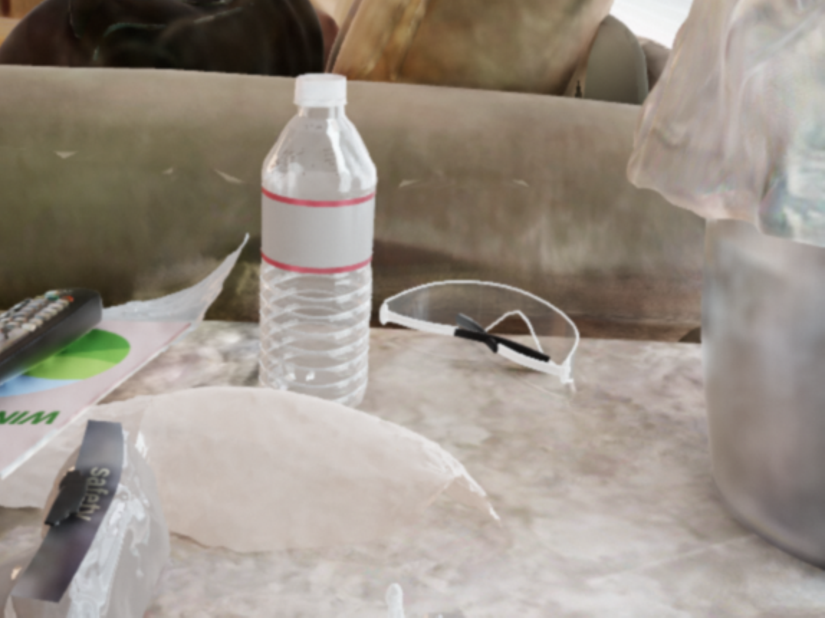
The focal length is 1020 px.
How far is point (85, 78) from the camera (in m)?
0.778
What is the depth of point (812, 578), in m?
0.470
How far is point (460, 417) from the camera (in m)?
0.604
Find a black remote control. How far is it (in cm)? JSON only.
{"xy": [39, 332], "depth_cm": 58.9}
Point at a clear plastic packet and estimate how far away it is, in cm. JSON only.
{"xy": [120, 541], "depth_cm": 40.8}
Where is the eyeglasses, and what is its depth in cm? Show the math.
Pixel: (421, 309)
Opposite edges: (404, 291), (576, 347)
Span in the image = sqrt((576 - 404)**2 + (347 - 291)**2) = 181 px
Real span ~ 12.5 cm
Depth = focal length * real span / span in the image = 1020 * 12.5 / 181 = 70.4 cm
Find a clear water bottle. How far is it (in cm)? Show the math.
Pixel: (326, 247)
Opposite edges: (261, 255), (372, 257)
Span in the image = sqrt((372 - 261)**2 + (257 - 255)**2) = 111 px
Real span ~ 6.2 cm
Depth = focal length * real span / span in the image = 1020 * 6.2 / 111 = 57.0 cm
